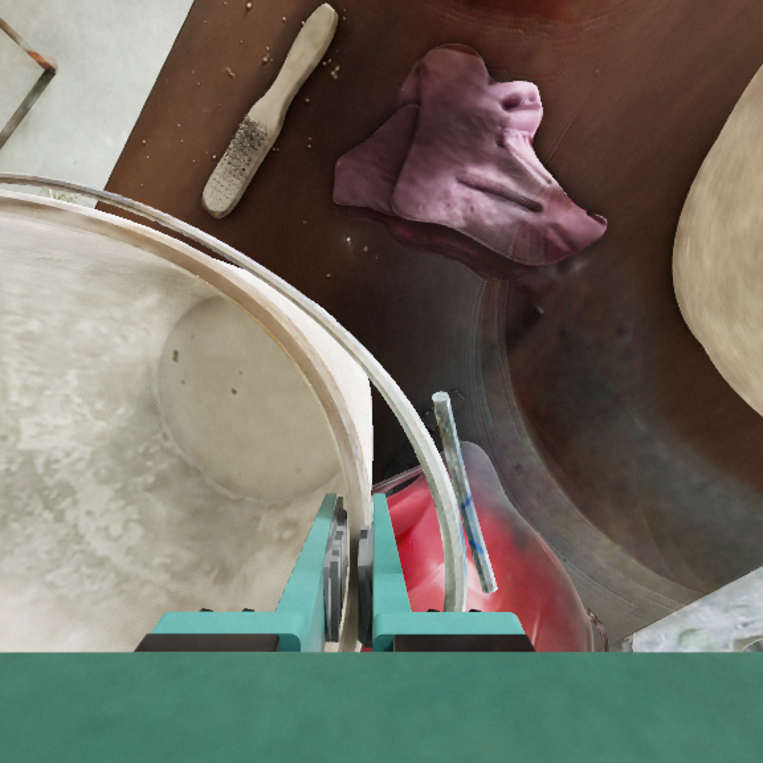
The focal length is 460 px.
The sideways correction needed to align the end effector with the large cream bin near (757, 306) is 18 cm to the right.
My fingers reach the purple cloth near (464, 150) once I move 8 cm to the right, 21 cm up and 26 cm forward.
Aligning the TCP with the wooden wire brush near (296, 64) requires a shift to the left.
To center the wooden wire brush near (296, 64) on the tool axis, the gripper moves 7 cm to the left and 31 cm up.
